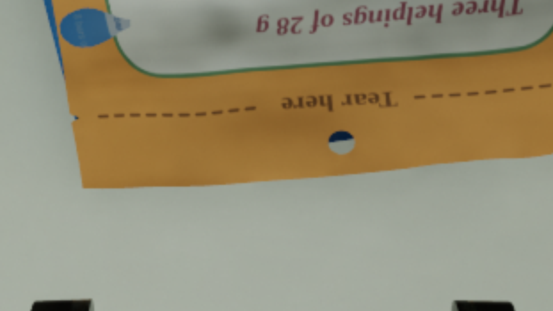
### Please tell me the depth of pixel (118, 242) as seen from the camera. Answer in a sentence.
Pixel (118, 242) is at a depth of 35.9 cm.

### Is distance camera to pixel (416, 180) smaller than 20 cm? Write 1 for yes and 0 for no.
0

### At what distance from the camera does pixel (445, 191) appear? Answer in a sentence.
The distance between the lens and pixel (445, 191) is 34.9 cm.

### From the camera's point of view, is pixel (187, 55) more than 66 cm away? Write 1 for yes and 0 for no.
0

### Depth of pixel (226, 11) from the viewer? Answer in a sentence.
Looking through the camera, pixel (226, 11) is about 28.6 cm away.

